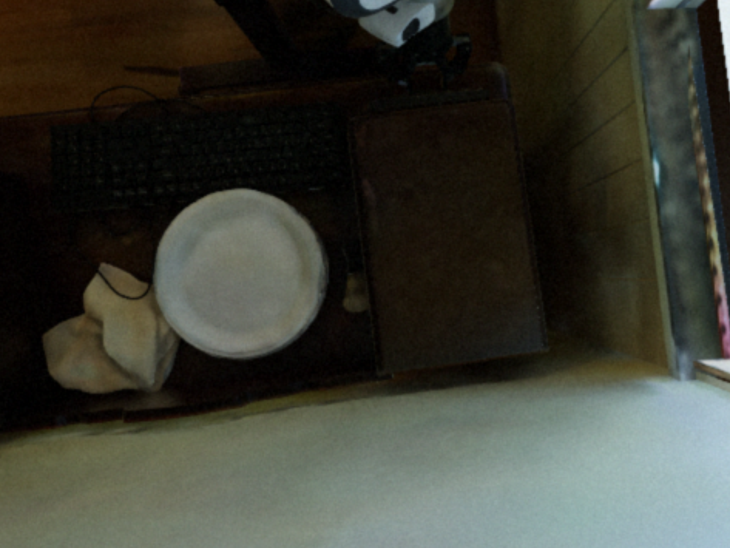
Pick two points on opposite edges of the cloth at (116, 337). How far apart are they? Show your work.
Physical span ≈ 19.0 cm
Edge pixels: (55, 326), (177, 349)
Span in pixels = √((177 - 55)² + (349 - 326)²) = 124 px
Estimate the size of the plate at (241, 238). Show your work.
Physical span ≈ 25.4 cm
Edge pixels: (179, 332), (297, 213)
Span in pixels = √((297 - 179)² + (332 - 213)²) = 168 px
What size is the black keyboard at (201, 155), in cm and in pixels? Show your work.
Physical span ≈ 44.6 cm
Edge pixels: (51, 169), (342, 143)
Span in pixels = √((342 - 51)² + (169 - 143)²) = 292 px
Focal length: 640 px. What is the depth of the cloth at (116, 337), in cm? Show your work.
Distance = focal length · physical span / span in pixels = 640 · 19.0 / 124 = 98.1 cm
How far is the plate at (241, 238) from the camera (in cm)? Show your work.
Distance = focal length · physical span / span in pixels = 640 · 25.4 / 168 = 96.8 cm
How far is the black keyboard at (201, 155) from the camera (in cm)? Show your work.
Distance = focal length · physical span / span in pixels = 640 · 44.6 / 292 = 97.8 cm
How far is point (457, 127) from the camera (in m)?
0.92
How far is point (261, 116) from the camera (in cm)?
100.2
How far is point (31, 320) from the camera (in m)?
0.99
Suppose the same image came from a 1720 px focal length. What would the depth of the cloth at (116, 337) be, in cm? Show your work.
Distance = focal length · physical span / span in pixels = 1720 · 19.0 / 124 = 263.5 cm
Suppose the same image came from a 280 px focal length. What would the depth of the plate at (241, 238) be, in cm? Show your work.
Distance = focal length · physical span / span in pixels = 280 · 25.4 / 168 = 42.3 cm
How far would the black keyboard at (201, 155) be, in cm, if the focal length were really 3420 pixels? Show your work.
Distance = focal length · physical span / span in pixels = 3420 · 44.6 / 292 = 522.4 cm
